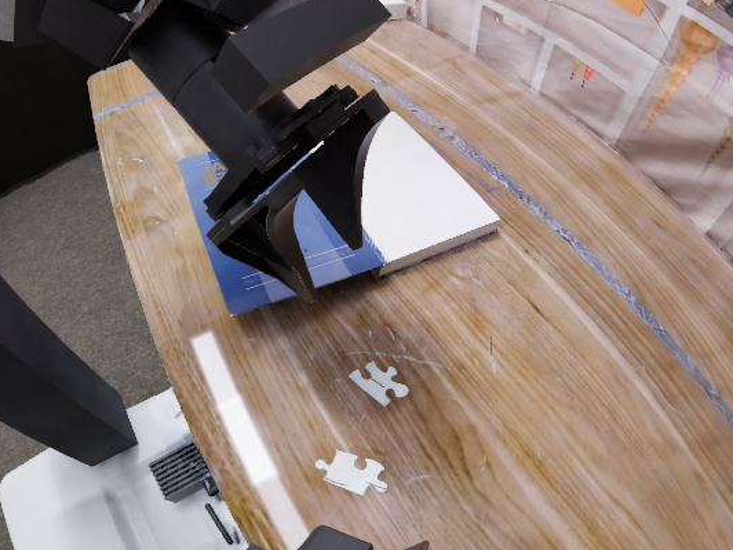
how far away is the surface at (452, 498) from the camera in this shot
Use centimeters.
30.6 centimetres
what is distance of the surface at (481, 443) to the camera
Use centimeters.
33.6 centimetres
Along the viewing direction, how far away is the surface at (336, 108) in centimeters?
21.6 centimetres
the depth at the surface at (412, 397) in centimeters?
35.8 centimetres
The surface at (336, 108) and the surface at (349, 385): distance in centimeters?
23.6 centimetres
